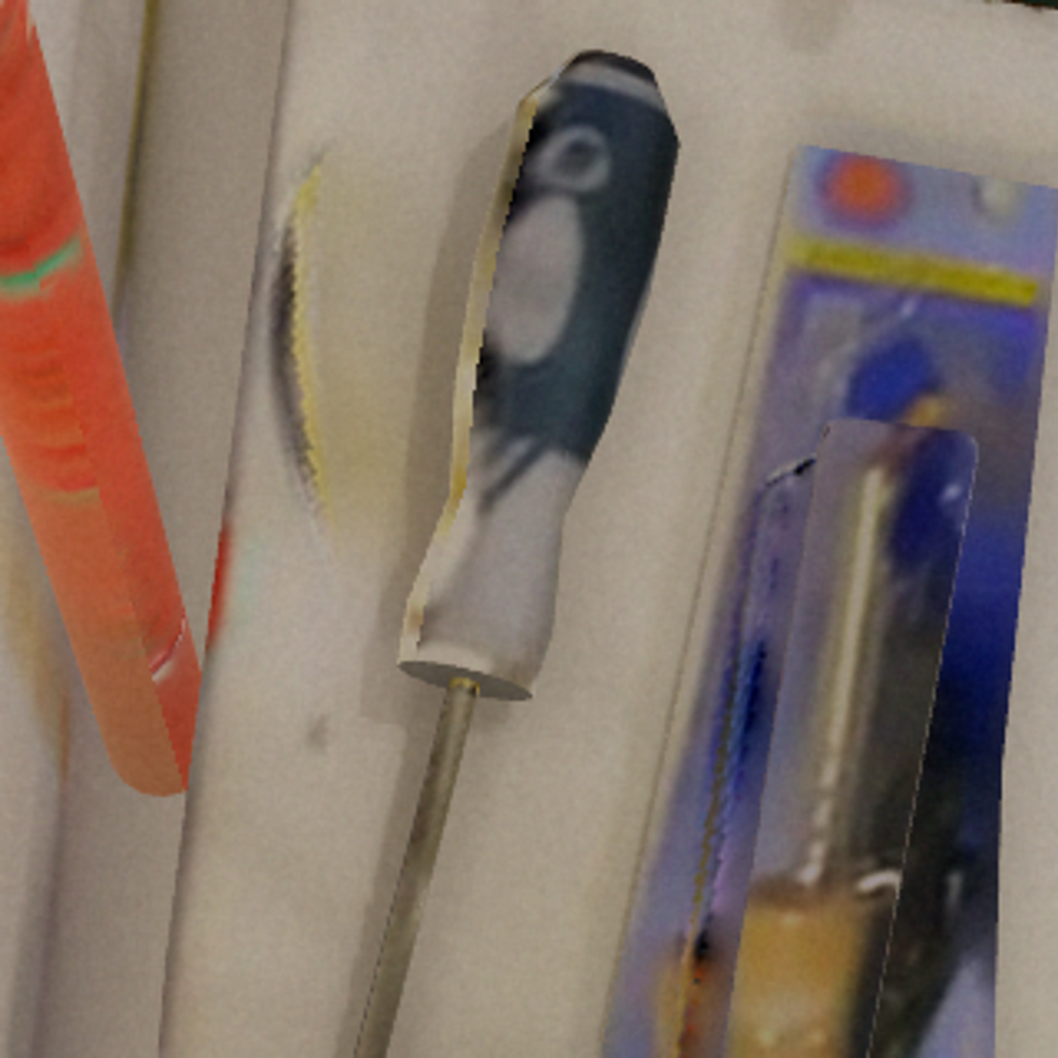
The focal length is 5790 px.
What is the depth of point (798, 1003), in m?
1.062
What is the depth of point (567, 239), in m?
1.084
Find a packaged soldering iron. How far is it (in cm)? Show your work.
Position in the image: (755, 894)
Edge pixels: (697, 599), (1014, 654)
Size in the image = √((1014 − 697)² + (654 − 599)²) = 322 px
True size ≈ 6.1 cm
Distance = focal length × true size / size in the image = 5790 × 6.1 / 322 = 109.7 cm
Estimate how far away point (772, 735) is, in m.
1.077
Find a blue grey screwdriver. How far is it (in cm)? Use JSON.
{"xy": [524, 358], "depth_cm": 108.1}
